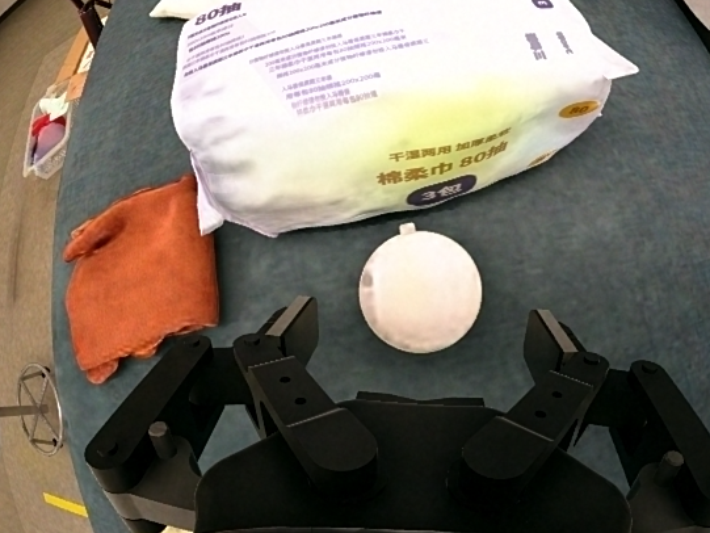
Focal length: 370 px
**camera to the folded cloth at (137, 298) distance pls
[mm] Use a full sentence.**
Looking through the camera, the folded cloth at (137, 298) is about 197 mm away.

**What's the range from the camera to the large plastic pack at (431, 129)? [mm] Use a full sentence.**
The z-distance from the camera to the large plastic pack at (431, 129) is 130 mm.

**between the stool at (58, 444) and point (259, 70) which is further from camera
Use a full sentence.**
When the stool at (58, 444) and point (259, 70) are compared by camera distance, the farther is the stool at (58, 444).

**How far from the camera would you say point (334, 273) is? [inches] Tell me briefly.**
The camera sees point (334, 273) at a depth of 8.4 in.

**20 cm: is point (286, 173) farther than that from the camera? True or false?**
false

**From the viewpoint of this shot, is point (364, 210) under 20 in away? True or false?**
true

